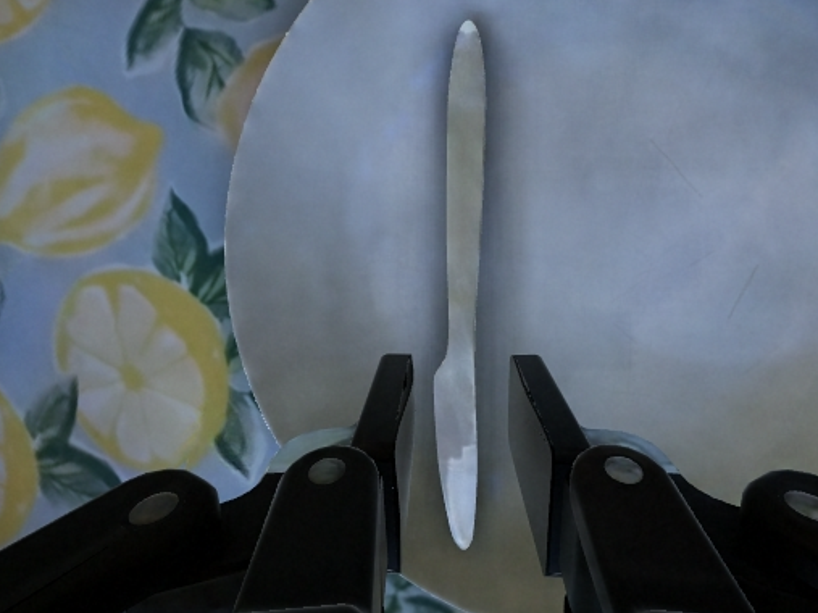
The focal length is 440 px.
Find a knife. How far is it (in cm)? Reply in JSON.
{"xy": [455, 428], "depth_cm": 12.8}
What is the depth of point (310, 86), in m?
0.133
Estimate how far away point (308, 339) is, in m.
0.140
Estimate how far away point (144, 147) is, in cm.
16.8
